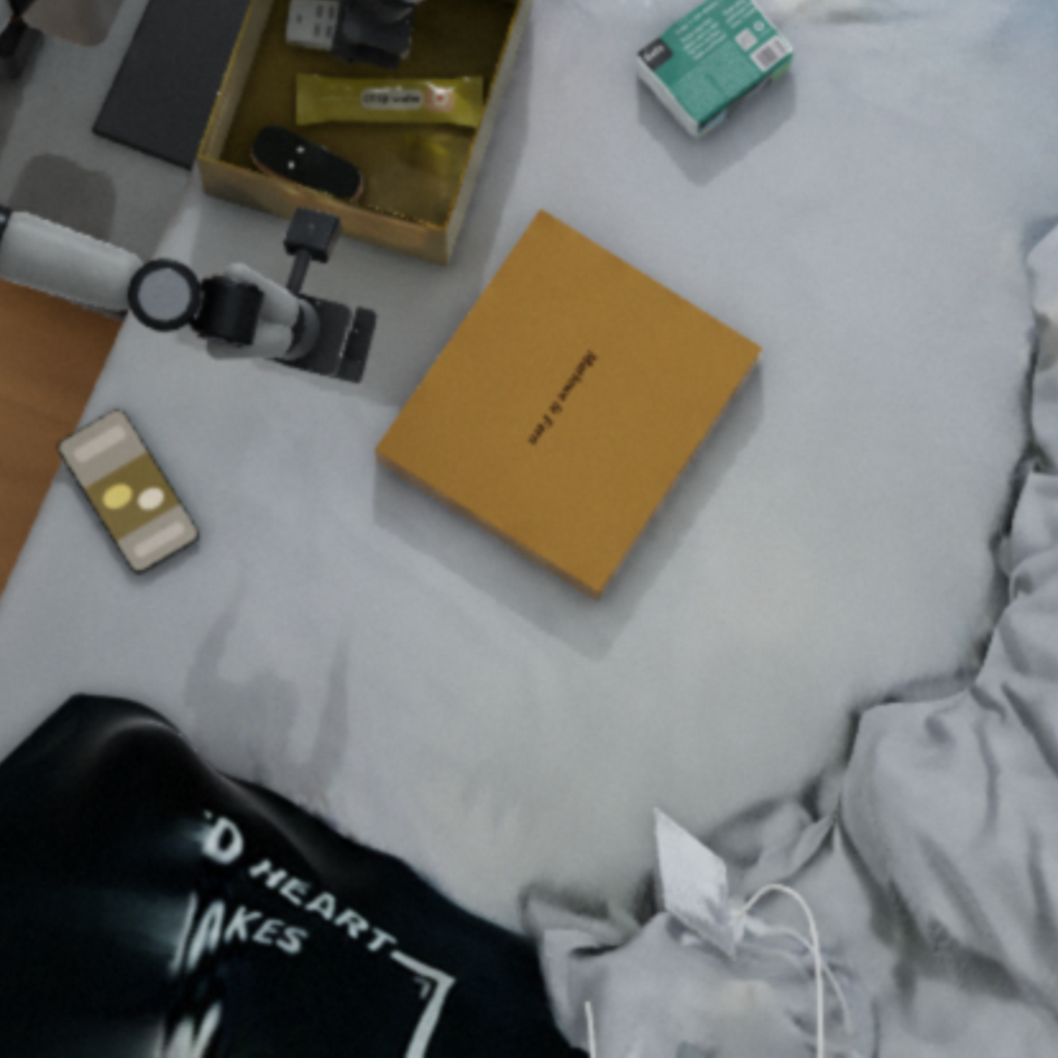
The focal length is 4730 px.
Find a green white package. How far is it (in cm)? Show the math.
Location: (729, 44)
Edge pixels: (663, 102), (766, 17)
Size in pixels = √((766 − 663)² + (102 − 17)²) = 134 px
Real size ≈ 13.1 cm
Distance = focal length × real size ÷ size in pixels = 4730 × 13.1 ÷ 134 = 462.4 cm
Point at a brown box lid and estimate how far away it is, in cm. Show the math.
Location: (558, 399)
Edge pixels: (484, 528), (651, 278)
Size in pixels = √((651 − 484)² + (528 − 278)²) = 301 px
Real size ≈ 29.3 cm
Distance = focal length × real size ÷ size in pixels = 4730 × 29.3 ÷ 301 = 460.4 cm
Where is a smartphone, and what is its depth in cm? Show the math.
Location: (126, 471)
Edge pixels: (87, 425), (169, 556)
Size in pixels = √((169 − 87)² + (556 − 425)²) = 155 px
Real size ≈ 15.1 cm
Distance = focal length × real size ÷ size in pixels = 4730 × 15.1 ÷ 155 = 460.8 cm
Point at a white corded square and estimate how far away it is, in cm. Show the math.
Location: (698, 882)
Edge pixels: (662, 889), (725, 881)
Size in pixels = √((725 − 662)² + (889 − 881)²) = 64 px
Real size ≈ 5.9 cm
Distance = focal length × real size ÷ size in pixels = 4730 × 5.9 ÷ 64 = 436.0 cm
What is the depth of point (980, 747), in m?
4.362
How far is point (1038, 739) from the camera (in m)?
4.342
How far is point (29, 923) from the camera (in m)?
4.270
